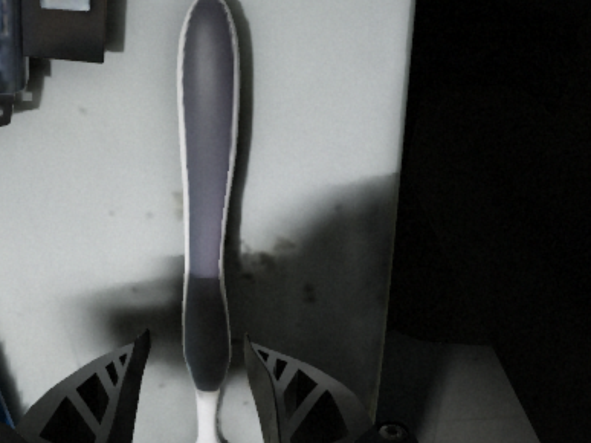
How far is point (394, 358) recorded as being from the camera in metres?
1.193

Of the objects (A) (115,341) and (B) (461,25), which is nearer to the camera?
(A) (115,341)

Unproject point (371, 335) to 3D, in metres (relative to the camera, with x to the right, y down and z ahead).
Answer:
(0.025, 0.039, 0.230)

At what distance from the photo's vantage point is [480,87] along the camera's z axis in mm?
777

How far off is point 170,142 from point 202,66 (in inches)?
1.21

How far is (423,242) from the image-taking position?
3.263 feet

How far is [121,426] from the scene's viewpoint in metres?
0.140

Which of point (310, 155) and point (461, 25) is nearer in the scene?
point (310, 155)

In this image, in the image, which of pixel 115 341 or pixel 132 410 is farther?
pixel 115 341

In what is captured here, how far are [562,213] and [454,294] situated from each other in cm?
52.2

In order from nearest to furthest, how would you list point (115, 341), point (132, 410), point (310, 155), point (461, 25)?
point (132, 410) → point (310, 155) → point (115, 341) → point (461, 25)

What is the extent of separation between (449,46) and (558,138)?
0.546 ft

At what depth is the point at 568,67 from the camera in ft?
2.605

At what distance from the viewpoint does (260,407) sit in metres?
0.166

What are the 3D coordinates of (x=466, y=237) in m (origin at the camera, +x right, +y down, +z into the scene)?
(0.154, 0.016, 0.633)

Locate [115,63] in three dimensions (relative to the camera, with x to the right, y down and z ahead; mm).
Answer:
(-47, -41, 171)

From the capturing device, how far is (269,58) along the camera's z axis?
0.574ft

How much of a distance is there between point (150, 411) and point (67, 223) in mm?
84

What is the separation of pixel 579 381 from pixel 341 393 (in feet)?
1.125

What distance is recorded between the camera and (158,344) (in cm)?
22.2

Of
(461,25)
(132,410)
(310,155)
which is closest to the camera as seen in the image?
(132,410)

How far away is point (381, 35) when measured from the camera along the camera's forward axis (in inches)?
6.92

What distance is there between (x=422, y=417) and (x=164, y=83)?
3.975 ft
